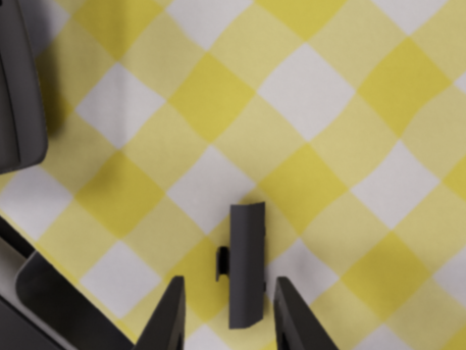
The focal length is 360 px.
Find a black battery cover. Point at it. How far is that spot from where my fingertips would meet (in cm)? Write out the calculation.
Where the fingertips would meet: at (230, 288), depth ≈ 11.3 cm
Black battery cover: at (242, 236), depth ≈ 15.7 cm
Forward = object depth − fingertip depth = 15.7 − 11.3 = 4.4 cm
Right of the fingertips ≈ 0.7 cm
Down from the fingertips ≈ -0.7 cm
Total distance = √(forward² + right² + down²) = √(4.4² + 0.7² + (-0.7)²) = 4.5 cm
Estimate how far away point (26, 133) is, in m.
0.137
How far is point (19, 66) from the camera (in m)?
0.132
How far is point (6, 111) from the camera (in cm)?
13.0
